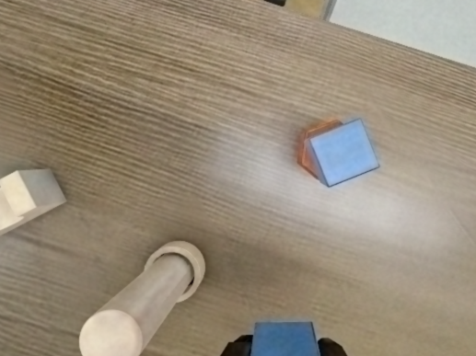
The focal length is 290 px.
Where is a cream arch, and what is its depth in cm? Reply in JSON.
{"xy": [43, 190], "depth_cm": 20.5}
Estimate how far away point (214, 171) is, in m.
0.222
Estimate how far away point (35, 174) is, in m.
0.206
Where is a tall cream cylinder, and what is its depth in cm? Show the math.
Position in the image: (139, 301)
Edges: (119, 292), (156, 330)
Size in the image = √((156 − 119)² + (330 − 292)²) = 53 px
True size ≈ 2.8 cm
Distance from the camera = focal length × true size / size in the image = 290 × 2.8 / 53 = 15.3 cm
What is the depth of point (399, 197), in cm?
22.2
